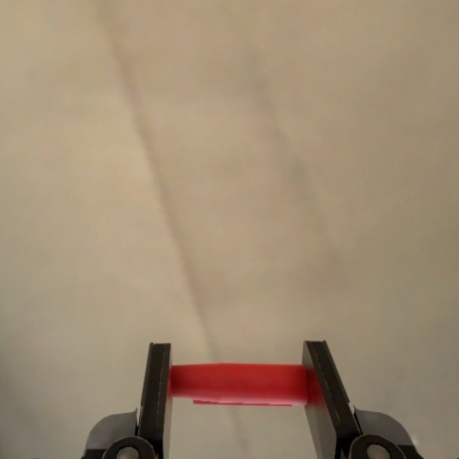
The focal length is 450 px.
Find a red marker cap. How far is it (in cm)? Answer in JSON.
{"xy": [241, 386], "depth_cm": 13.6}
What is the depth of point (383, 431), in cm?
11.0
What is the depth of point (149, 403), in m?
0.12
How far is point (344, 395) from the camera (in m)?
0.12
